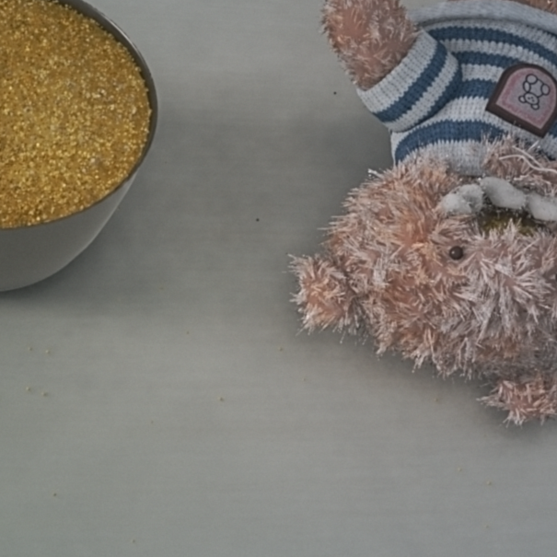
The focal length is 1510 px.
distance from the brown teddy bear at (502, 260) to point (198, 336) is roughly 14.7 centimetres
The image puts the brown teddy bear at (502, 260) at a depth of 63.9 centimetres.
Ranking point (207, 21) and point (198, 336) by depth, the farther comes out as point (207, 21).
